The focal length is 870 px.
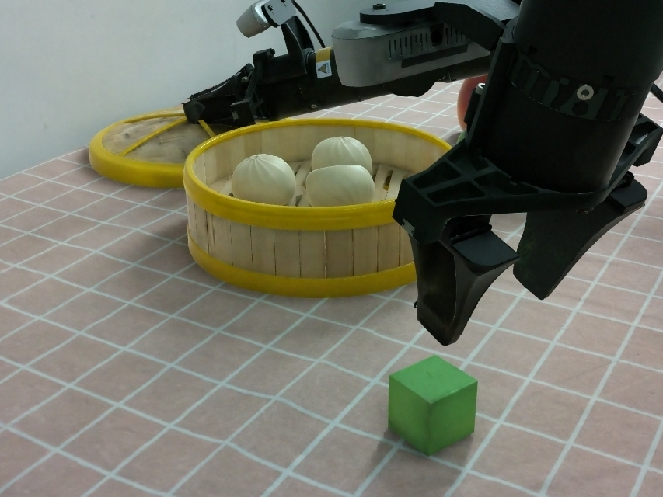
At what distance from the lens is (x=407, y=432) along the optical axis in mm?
465

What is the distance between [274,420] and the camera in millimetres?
483

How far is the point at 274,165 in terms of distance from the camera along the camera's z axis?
68.7cm

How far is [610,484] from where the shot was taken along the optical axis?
43.6cm

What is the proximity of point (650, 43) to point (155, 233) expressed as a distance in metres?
0.49

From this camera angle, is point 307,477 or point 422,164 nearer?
point 307,477

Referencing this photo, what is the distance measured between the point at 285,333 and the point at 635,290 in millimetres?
252

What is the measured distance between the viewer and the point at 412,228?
0.34m

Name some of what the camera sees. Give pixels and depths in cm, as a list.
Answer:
- green cube (419, 406): 44.9 cm

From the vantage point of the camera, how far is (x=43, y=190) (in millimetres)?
809

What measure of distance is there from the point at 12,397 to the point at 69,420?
0.05m

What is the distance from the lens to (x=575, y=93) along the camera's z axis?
1.037 feet

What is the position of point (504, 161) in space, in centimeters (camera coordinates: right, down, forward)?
(6.8, -3.5, 34.6)

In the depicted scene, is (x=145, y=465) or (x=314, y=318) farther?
(x=314, y=318)

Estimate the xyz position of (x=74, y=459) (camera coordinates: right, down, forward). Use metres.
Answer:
(-0.136, 0.112, 0.459)

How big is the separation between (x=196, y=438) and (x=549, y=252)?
8.34 inches

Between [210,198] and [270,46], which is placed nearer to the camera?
[210,198]

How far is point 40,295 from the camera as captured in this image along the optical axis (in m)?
0.62
